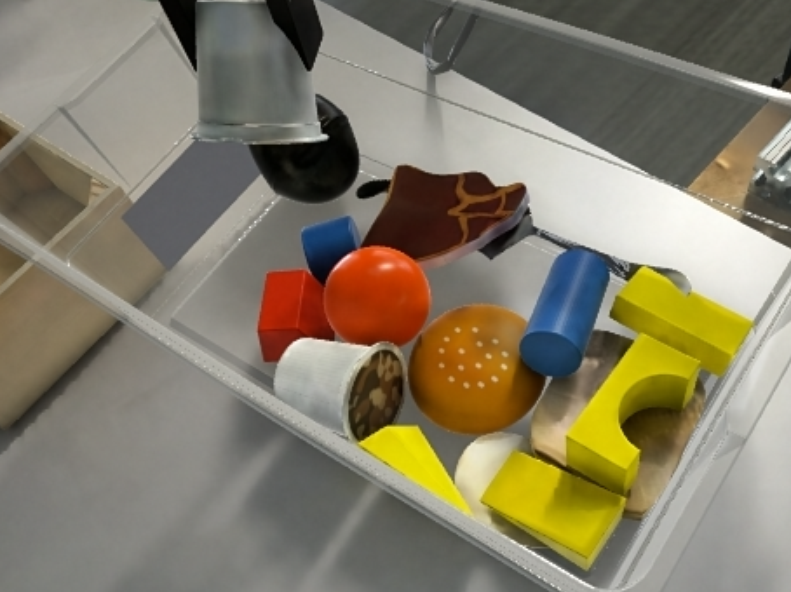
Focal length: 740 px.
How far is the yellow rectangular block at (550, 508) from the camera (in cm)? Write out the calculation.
Real span ~ 3.0 cm
Opposite edges: (533, 536), (571, 475)
Span in pixels = sqrt((571 - 533)**2 + (536 - 475)**2) = 72 px
Depth = focal length * real span / span in pixels = 740 * 3.0 / 72 = 30.8 cm
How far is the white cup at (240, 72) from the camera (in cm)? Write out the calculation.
Real span ~ 3.9 cm
Opposite edges: (196, 72), (311, 72)
Span in pixels = 311 - 196 = 115 px
Depth = focal length * real span / span in pixels = 740 * 3.9 / 115 = 25.1 cm
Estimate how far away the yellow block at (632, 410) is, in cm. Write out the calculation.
Real span ~ 6.4 cm
Opposite edges: (587, 476), (674, 349)
Span in pixels = sqrt((674 - 587)**2 + (476 - 349)**2) = 154 px
Depth = focal length * real span / span in pixels = 740 * 6.4 / 154 = 30.8 cm
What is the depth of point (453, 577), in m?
0.325
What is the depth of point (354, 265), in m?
0.338
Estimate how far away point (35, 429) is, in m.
0.395
